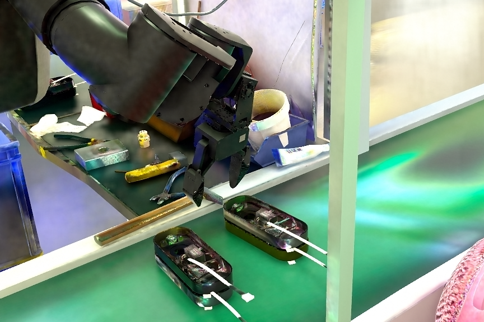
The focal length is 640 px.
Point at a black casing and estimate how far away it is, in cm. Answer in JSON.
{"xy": [202, 274], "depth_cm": 103.2}
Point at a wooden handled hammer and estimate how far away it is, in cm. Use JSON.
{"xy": [112, 236], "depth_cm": 115.0}
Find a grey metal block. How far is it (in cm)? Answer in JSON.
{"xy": [116, 151], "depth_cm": 148.2}
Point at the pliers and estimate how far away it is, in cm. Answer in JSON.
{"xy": [49, 148], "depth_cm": 154.7}
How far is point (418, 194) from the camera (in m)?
1.33
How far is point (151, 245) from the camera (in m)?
1.18
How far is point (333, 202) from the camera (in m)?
0.78
